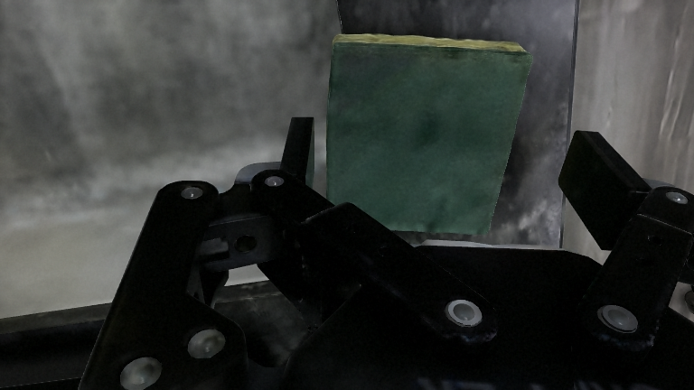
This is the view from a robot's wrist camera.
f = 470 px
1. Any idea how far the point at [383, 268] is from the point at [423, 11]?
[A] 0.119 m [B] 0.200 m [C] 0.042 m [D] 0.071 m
A
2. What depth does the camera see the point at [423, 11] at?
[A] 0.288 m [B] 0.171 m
B
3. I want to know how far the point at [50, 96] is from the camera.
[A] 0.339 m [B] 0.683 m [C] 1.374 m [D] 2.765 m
A
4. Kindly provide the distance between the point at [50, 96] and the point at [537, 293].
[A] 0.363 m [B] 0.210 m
A
